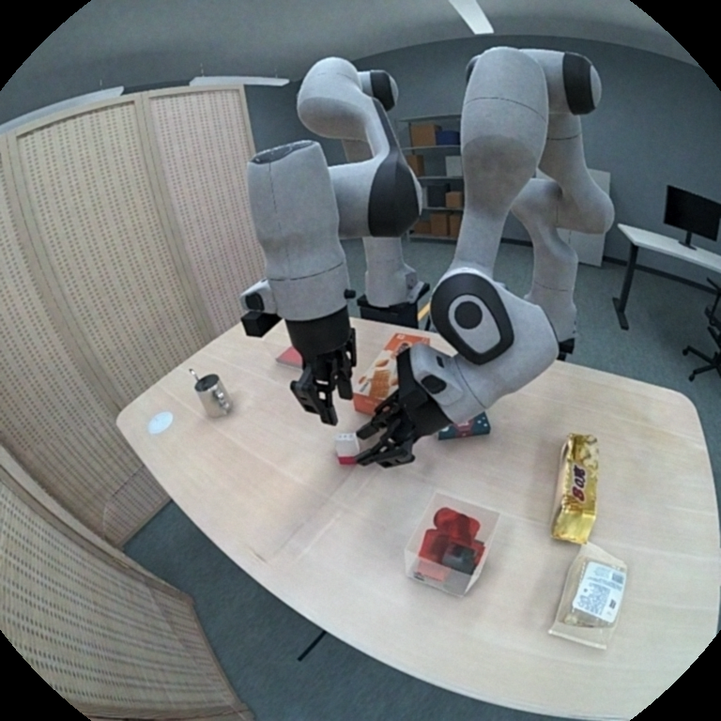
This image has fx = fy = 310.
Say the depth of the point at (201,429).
62.4 centimetres
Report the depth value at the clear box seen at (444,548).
27.0 centimetres
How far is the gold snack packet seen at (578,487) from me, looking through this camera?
34.4 centimetres
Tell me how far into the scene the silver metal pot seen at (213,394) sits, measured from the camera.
61.9 centimetres
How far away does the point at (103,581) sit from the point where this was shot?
46.2 centimetres
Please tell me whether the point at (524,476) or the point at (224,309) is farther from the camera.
the point at (224,309)
